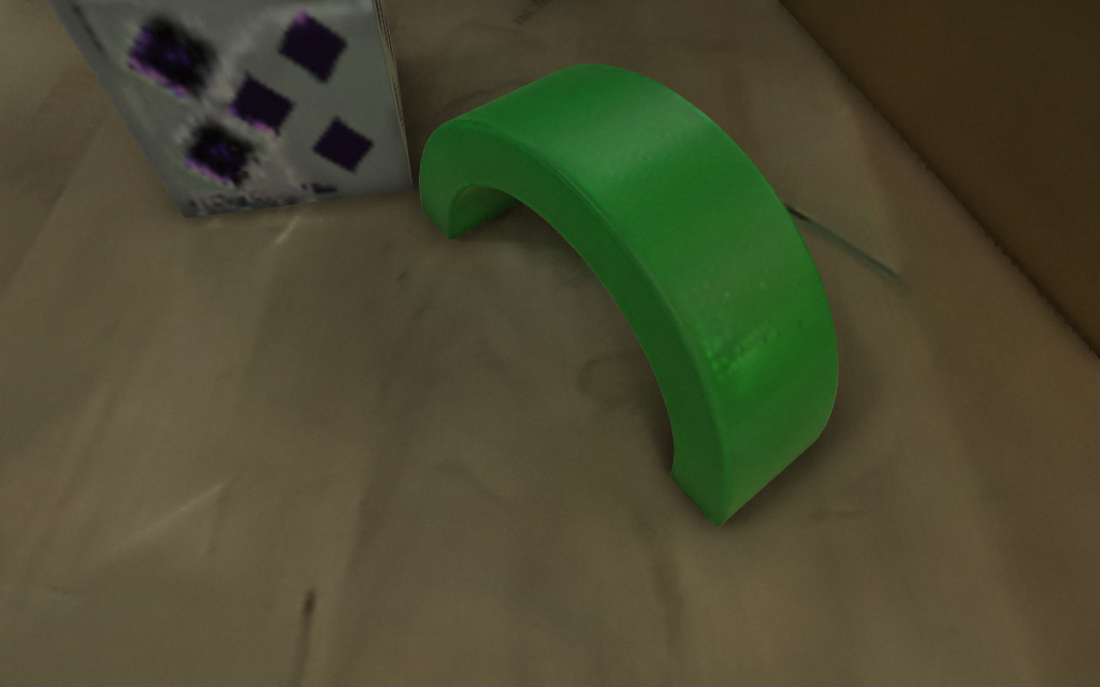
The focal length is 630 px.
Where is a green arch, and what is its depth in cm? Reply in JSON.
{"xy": [689, 272], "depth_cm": 13.2}
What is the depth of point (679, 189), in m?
0.137
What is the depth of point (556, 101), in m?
0.153
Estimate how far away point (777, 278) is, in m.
0.140
